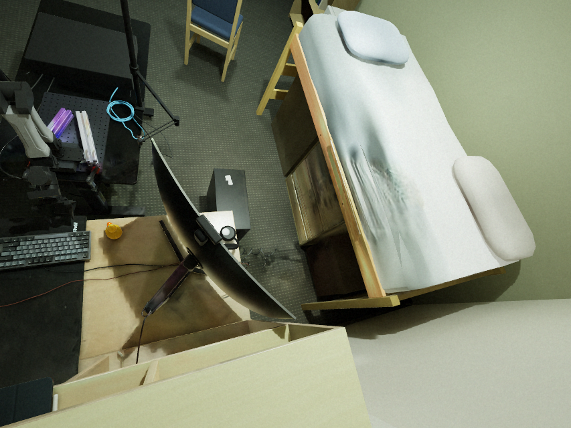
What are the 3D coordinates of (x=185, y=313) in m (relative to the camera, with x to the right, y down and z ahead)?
(-0.467, 0.457, 1.117)

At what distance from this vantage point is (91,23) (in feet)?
4.864

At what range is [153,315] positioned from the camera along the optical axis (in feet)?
3.487

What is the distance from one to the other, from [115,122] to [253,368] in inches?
58.11

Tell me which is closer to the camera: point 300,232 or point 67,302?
point 67,302

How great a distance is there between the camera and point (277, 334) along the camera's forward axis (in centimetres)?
78.0

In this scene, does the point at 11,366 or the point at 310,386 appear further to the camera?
the point at 11,366

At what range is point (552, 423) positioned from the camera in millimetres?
586

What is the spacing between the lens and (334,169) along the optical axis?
1.673 m

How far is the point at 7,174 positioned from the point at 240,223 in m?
1.181

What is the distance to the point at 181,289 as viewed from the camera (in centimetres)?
114.4

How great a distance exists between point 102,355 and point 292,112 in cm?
219.6

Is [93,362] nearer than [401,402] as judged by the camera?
No

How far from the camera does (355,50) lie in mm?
1724

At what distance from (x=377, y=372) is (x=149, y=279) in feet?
3.476

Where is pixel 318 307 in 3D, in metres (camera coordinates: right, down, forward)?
(0.245, 0.712, 1.926)

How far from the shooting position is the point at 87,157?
1151 mm
